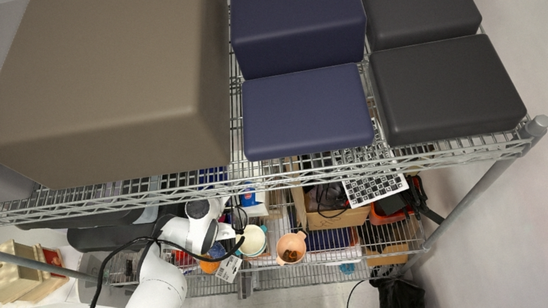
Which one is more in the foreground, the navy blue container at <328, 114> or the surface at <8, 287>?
navy blue container at <328, 114>
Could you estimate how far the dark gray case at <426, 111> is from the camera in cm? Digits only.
57.9
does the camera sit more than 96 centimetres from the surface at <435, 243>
Yes
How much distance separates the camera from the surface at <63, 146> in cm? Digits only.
55.2
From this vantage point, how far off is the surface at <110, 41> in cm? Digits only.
59.9
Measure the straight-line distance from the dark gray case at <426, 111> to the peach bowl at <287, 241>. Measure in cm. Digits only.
96.6
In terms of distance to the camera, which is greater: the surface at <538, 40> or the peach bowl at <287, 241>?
peach bowl at <287, 241>
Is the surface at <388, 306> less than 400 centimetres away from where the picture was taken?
Yes
